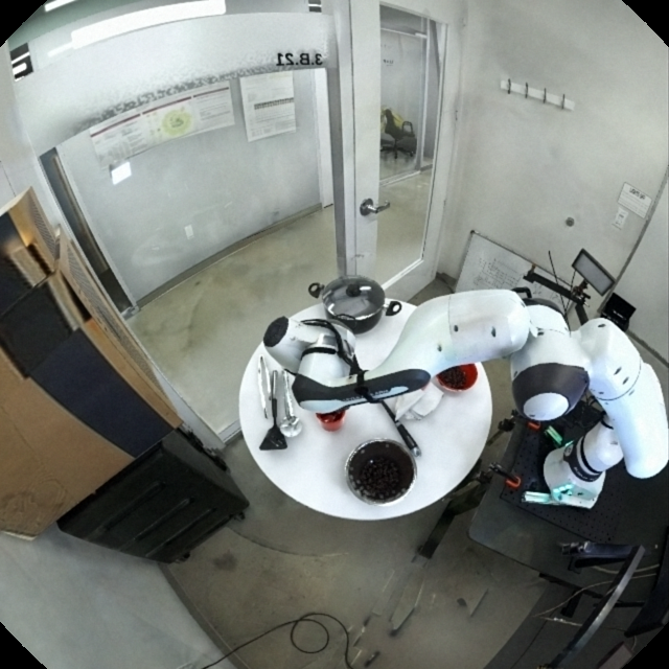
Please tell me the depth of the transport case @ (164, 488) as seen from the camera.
Roughly 780 mm.
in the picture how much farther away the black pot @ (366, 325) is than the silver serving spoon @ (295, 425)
Roughly 193 mm.
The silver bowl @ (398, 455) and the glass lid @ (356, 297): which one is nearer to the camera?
The silver bowl.
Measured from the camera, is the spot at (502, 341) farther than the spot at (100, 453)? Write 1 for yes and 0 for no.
0
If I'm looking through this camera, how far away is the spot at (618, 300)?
Roughly 1307 mm.
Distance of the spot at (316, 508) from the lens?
Roughly 773 mm.
